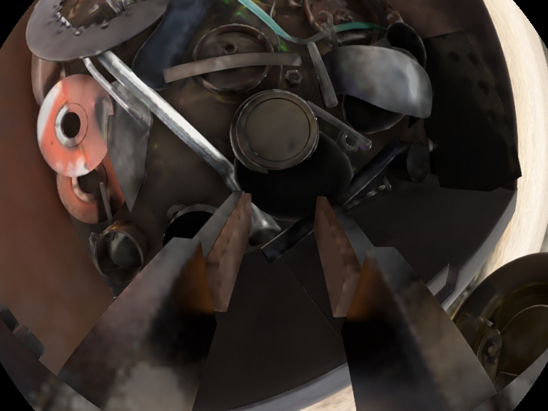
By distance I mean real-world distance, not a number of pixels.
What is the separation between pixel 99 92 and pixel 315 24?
0.129 meters

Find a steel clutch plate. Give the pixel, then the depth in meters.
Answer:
(135, 21), 0.066 meters

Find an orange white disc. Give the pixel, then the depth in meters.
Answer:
(56, 143), 0.075 meters

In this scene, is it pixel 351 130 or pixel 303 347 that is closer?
pixel 303 347

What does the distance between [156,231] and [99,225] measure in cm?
3.9

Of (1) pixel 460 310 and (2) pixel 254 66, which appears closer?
(2) pixel 254 66

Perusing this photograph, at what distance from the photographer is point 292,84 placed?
0.107m

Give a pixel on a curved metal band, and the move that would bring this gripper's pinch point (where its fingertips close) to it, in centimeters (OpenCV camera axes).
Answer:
(347, 68), offset (3.2, -7.0, 0.1)

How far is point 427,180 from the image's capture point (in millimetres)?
153

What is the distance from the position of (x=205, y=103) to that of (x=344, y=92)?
0.074 meters

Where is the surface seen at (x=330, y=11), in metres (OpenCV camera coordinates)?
(0.038, -0.132, 0.103)

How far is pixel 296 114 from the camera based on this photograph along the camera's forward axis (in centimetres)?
9.4

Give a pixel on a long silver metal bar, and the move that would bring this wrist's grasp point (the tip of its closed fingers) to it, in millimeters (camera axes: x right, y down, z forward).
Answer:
[148, 97], offset (-65, -55, -2)

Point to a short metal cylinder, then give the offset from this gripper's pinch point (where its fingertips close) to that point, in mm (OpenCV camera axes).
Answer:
(275, 121), offset (-3, -40, 7)

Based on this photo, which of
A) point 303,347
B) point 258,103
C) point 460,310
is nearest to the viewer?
point 303,347

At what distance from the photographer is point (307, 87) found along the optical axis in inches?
4.60

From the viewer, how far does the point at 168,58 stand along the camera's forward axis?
0.264ft

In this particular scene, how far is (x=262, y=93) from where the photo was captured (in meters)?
0.090

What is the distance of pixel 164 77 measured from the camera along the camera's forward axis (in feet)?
0.264

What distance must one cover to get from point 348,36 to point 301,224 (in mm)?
130

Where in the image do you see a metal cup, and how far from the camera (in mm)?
(124, 259), 108 mm

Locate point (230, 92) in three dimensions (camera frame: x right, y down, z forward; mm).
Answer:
(-22, -58, 100)

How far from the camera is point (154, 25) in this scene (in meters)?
0.081
